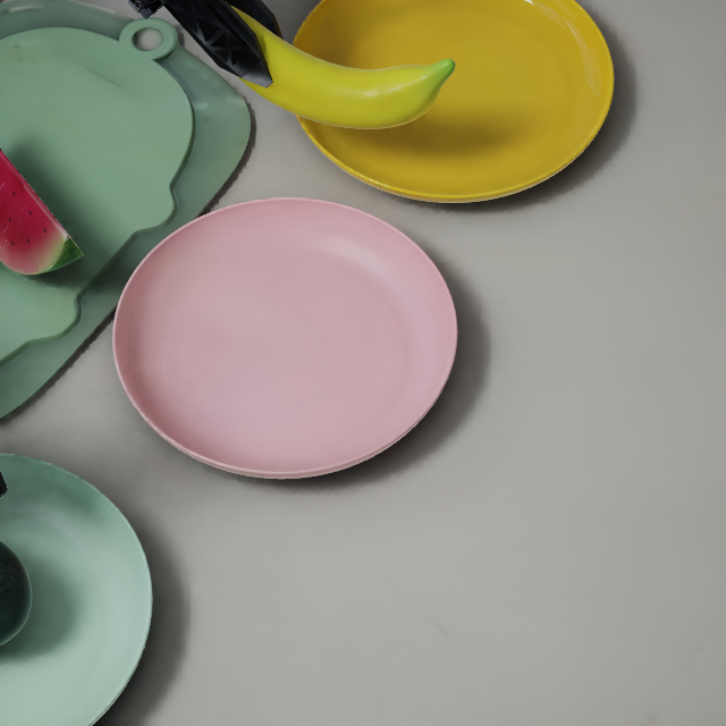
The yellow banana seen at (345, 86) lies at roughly 138 centimetres from the camera.
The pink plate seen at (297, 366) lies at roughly 136 centimetres from the camera.
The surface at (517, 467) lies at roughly 132 centimetres from the camera.
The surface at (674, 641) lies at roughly 126 centimetres from the camera.
